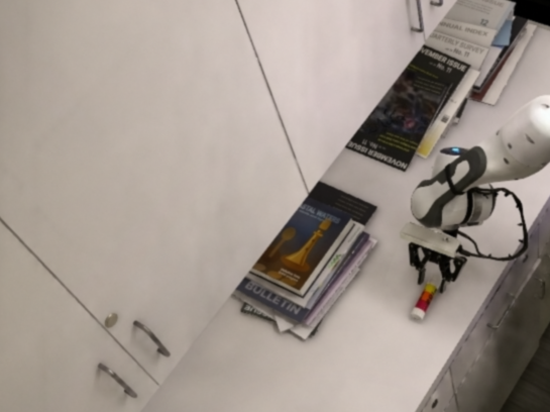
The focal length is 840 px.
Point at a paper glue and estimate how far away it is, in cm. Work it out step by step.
Location: (426, 294)
Edges: (415, 318), (432, 285)
Size in pixels = √((432 − 415)² + (318 − 285)²) = 37 px
True size ≈ 9.0 cm
Depth = focal length × true size ÷ size in pixels = 840 × 9.0 ÷ 37 = 204.3 cm
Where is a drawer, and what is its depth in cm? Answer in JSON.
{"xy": [434, 401], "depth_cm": 194.3}
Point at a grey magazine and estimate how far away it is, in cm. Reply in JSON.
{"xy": [468, 33], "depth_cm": 231.3}
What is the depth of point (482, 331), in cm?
206.7
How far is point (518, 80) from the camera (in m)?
2.318
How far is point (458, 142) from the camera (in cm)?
223.4
